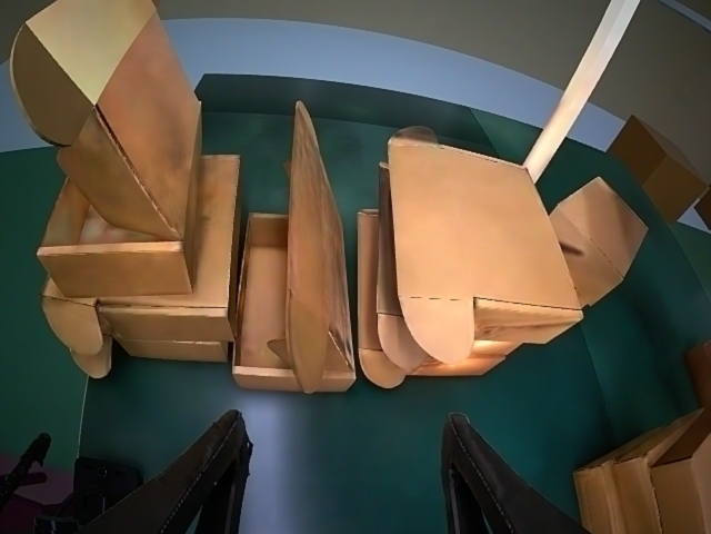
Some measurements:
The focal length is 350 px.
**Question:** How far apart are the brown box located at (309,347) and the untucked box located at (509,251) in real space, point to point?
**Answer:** Straight line: 18 cm.

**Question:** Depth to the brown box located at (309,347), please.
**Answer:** Looks like 19 cm.

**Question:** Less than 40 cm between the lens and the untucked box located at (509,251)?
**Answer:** Yep.

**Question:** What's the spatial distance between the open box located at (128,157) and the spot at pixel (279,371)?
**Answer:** The distance is about 21 cm.

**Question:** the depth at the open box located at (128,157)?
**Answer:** 15 cm.

